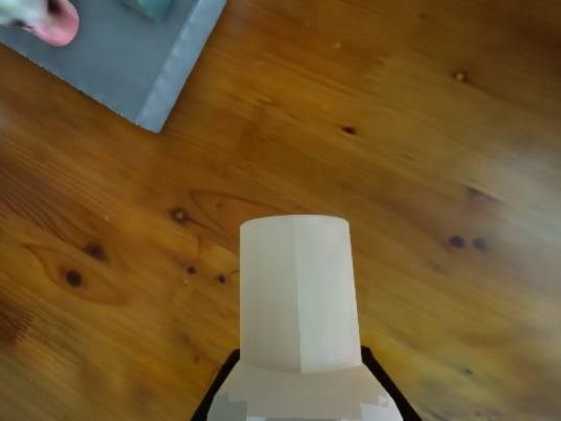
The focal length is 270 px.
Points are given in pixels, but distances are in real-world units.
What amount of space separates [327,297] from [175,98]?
18.6 cm

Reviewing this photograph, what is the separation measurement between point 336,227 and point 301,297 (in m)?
0.02

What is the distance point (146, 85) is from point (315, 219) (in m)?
0.16

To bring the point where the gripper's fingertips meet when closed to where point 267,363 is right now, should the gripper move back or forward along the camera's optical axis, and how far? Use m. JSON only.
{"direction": "back", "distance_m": 0.025}

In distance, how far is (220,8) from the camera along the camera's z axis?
18.9 cm

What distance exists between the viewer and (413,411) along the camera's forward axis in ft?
0.20

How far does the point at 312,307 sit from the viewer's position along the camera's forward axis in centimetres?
6.7

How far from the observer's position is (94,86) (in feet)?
0.60

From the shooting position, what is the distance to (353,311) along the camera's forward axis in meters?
0.07

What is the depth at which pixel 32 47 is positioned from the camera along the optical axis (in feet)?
0.63

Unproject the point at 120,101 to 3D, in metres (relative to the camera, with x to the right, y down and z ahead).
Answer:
(-0.104, -0.071, 0.181)

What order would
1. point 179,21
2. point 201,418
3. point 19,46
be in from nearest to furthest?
point 201,418 → point 179,21 → point 19,46

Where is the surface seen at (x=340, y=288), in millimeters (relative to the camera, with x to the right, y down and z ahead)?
(16, 21, 72)

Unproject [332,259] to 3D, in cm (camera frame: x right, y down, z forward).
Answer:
(1.4, 1.3, 7.2)

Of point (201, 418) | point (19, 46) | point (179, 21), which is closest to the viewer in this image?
point (201, 418)

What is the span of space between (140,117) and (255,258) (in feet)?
0.50

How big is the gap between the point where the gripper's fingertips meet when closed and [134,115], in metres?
0.17

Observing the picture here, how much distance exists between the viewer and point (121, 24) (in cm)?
17.9

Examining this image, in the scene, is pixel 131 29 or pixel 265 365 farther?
pixel 131 29

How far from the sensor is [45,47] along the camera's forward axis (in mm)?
189

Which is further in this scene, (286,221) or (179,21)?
(179,21)

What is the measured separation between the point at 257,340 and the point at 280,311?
1.0cm

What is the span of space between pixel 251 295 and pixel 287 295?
0.01 metres

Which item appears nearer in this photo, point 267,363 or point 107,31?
point 267,363

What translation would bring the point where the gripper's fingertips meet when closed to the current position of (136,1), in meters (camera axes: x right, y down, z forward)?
(-0.087, -0.168, 0.064)

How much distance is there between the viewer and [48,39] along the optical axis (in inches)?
7.06
